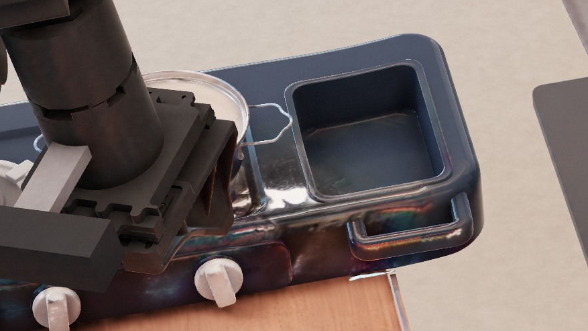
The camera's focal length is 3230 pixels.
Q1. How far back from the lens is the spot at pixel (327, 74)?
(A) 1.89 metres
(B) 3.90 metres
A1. (A)

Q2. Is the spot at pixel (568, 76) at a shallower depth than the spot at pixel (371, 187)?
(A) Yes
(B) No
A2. (B)

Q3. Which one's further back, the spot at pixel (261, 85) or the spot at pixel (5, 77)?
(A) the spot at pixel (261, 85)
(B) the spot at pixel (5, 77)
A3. (A)

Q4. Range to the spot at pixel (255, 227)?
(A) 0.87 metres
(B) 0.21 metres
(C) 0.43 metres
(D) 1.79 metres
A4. (D)

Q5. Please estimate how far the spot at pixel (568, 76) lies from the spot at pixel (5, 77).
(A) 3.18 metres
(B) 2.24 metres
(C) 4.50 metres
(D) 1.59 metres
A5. (D)

